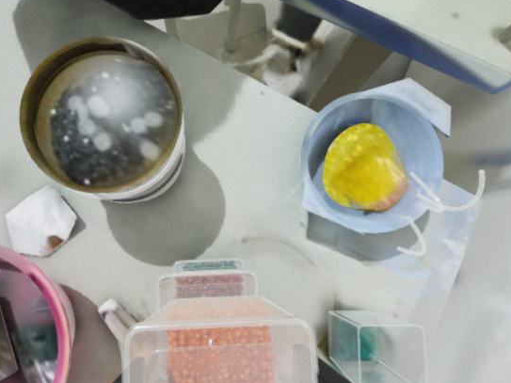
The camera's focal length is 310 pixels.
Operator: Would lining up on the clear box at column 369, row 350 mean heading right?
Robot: yep
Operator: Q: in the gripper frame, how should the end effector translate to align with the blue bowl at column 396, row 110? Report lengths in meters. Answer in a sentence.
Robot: In its own frame, the gripper should go toward the blue bowl at column 396, row 110 by 0.159 metres to the right and 0.084 metres up.
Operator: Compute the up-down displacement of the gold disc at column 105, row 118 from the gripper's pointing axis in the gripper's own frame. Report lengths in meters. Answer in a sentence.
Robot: Viewed through the wrist-mounted camera, the gold disc at column 105, row 118 is displaced vertically from the gripper's boresight by 0.079 metres up.
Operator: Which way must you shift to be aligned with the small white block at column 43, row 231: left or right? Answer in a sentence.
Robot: Measured against the claw, the small white block at column 43, row 231 lies left.
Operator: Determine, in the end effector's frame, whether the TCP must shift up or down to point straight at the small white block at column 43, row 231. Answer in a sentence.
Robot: For pointing at the small white block at column 43, row 231, the required vertical shift in gripper coordinates is down.
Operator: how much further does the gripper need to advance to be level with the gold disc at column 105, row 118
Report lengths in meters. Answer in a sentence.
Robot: The gripper's remaining advance to be level with the gold disc at column 105, row 118 is 0.139 metres.
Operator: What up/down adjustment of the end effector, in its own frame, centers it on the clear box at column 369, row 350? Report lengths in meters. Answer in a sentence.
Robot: For the arm to point straight at the clear box at column 369, row 350, its up/down shift in gripper coordinates is 0.112 metres down.
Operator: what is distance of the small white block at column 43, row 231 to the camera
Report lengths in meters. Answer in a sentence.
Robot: Measured from the camera, the small white block at column 43, row 231 is 0.281 metres away.
